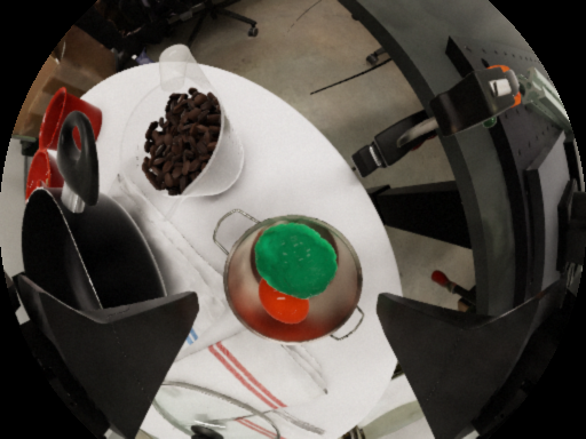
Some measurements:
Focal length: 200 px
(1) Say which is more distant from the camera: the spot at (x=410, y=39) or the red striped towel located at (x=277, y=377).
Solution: The red striped towel located at (x=277, y=377)
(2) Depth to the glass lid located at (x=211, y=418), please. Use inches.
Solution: 7.0 inches
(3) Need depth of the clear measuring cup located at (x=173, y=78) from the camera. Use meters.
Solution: 0.093 meters
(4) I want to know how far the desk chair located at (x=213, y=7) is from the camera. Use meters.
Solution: 0.640 meters
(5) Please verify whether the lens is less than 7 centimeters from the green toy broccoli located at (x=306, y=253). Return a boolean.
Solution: False
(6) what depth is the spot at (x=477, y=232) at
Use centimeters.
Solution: 8.8 centimeters
